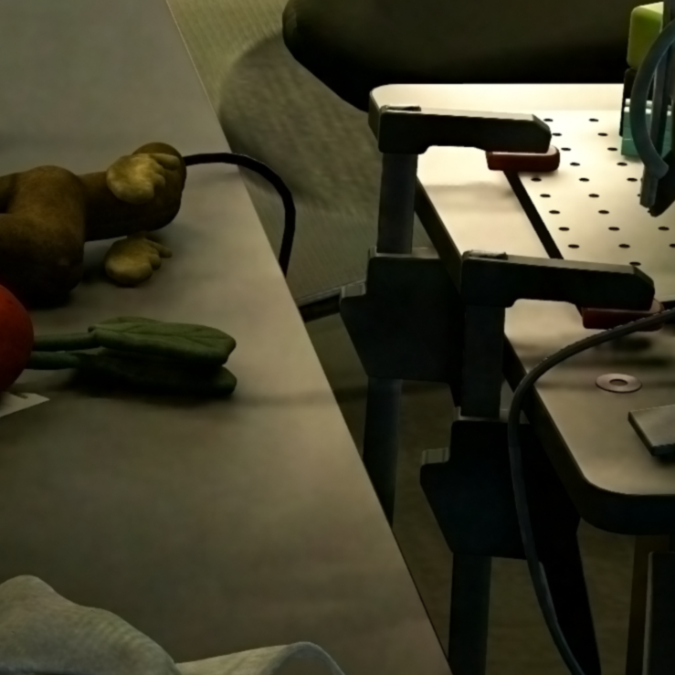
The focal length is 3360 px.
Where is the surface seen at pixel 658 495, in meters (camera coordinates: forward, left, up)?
(1.451, -0.138, -0.068)

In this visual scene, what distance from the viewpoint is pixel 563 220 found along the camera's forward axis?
1745mm

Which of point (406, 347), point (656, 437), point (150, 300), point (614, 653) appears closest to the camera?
point (656, 437)

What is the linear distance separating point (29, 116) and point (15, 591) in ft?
2.832

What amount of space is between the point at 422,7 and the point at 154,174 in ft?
4.936

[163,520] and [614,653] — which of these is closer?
[163,520]

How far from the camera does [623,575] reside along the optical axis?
338.1cm

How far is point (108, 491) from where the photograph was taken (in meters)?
1.732

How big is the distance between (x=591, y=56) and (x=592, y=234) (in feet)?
5.394

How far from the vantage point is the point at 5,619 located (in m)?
1.476

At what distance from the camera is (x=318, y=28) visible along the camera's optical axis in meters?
3.459

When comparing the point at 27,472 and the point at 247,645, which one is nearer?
the point at 247,645

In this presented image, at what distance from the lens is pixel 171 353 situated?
1.836 m

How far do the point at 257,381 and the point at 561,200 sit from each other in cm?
21.7

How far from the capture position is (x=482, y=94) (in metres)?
1.986

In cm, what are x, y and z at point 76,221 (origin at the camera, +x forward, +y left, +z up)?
(198.7, 15.4, 6.8)

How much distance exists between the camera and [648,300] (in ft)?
5.271
